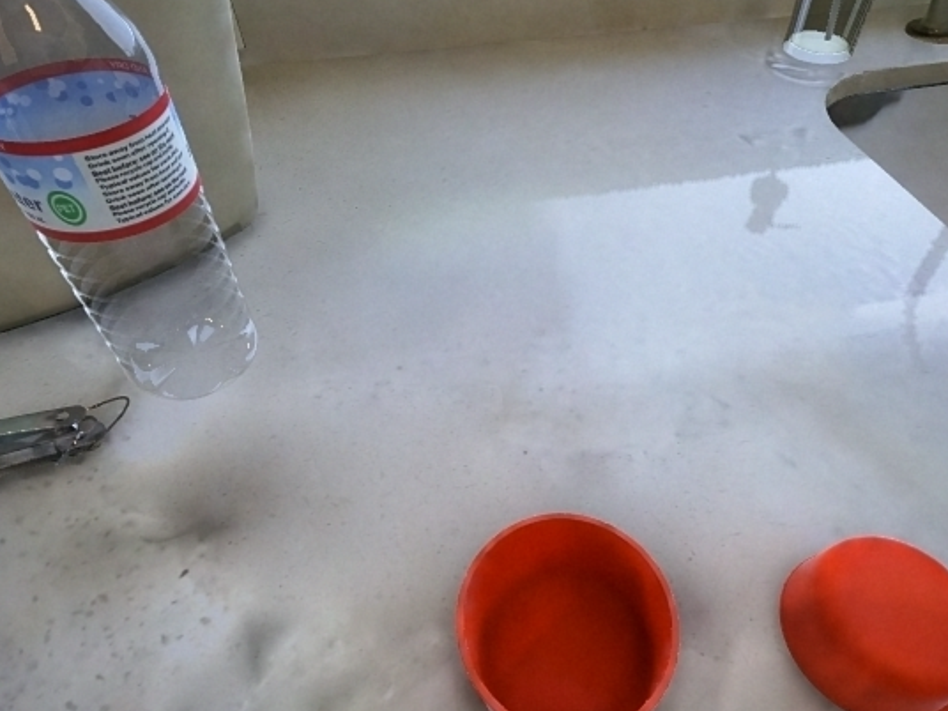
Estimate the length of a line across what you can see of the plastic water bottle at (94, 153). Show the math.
Actual size ≈ 6.5 cm
Endpoints: (18, 202), (173, 104)
Size in the image = √((173 − 18)² + (202 − 104)²) = 183 px
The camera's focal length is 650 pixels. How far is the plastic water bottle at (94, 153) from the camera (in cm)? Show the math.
Distance from the camera = focal length × actual size / size in the image = 650 × 6.5 / 183 = 23.1 cm
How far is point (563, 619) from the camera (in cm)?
24.5
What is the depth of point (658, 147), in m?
0.48
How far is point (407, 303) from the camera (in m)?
0.37
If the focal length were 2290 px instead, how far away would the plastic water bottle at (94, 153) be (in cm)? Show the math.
Distance from the camera = focal length × actual size / size in the image = 2290 × 6.5 / 183 = 81.3 cm
